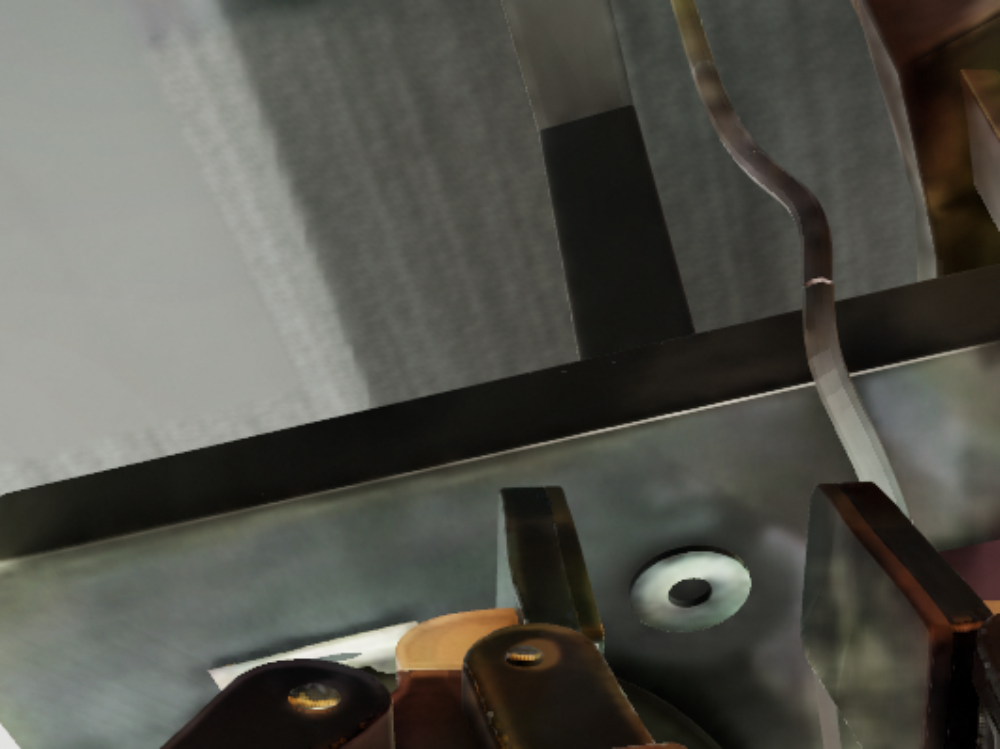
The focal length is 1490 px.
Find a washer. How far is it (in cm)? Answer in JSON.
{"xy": [675, 567], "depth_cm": 24.6}
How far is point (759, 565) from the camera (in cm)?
25.0
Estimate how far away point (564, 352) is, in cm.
133.2
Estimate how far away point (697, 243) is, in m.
1.25
